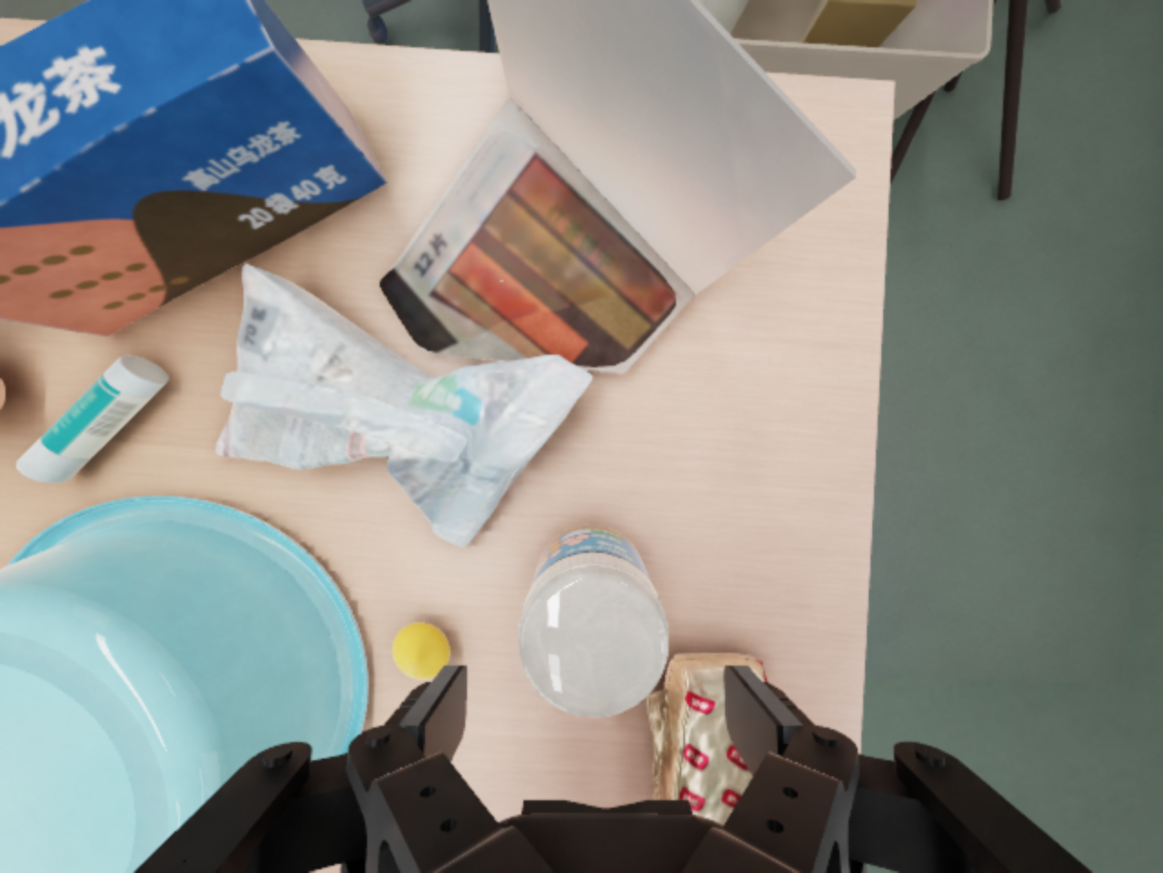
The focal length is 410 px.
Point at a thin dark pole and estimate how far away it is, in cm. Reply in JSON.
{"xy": [1005, 150], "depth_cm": 90.3}
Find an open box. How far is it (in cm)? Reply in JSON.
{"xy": [640, 71], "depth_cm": 14.4}
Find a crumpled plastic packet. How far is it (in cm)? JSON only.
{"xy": [467, 441], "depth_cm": 22.1}
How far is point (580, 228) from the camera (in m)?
0.243
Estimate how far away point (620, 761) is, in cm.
27.1
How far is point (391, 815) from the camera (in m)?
0.065
